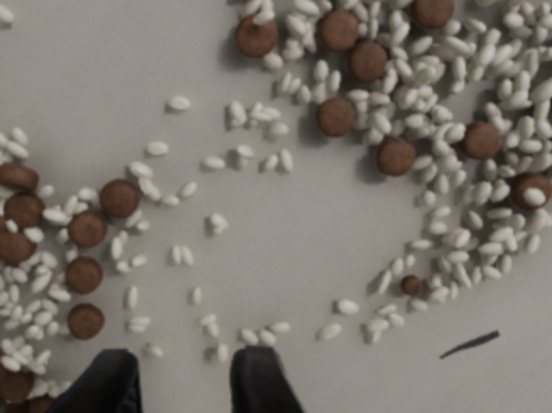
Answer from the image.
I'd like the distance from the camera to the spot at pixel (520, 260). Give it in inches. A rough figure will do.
4 in.
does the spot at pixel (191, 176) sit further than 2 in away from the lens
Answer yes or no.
Yes.
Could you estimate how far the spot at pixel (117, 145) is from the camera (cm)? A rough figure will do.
9 cm.
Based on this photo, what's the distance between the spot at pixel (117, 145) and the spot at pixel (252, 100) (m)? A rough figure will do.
0.03 m.
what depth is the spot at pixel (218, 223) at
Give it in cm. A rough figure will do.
10 cm.
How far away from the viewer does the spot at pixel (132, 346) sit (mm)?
109 mm.
